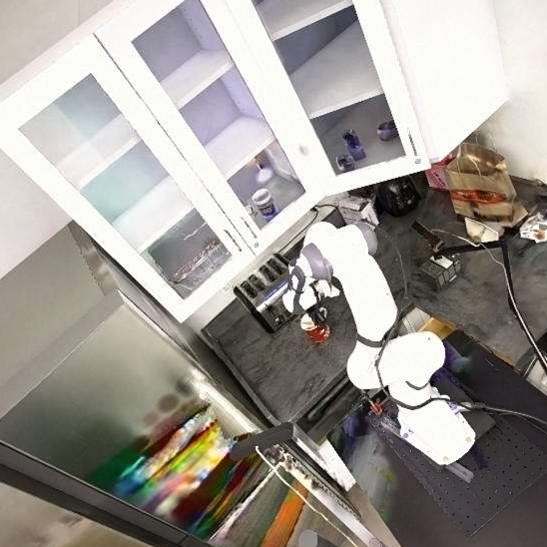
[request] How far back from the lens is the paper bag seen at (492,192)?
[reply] Approximately 1.71 metres.
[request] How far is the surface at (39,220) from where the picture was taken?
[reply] 1.62 metres or so.
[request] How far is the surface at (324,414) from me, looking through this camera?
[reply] About 2.07 metres from the camera.
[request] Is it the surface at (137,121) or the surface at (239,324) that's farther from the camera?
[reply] The surface at (239,324) is further away.
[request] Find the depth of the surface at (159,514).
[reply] Close to 1.41 metres.
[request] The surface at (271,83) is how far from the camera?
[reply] I'd say 1.46 metres.
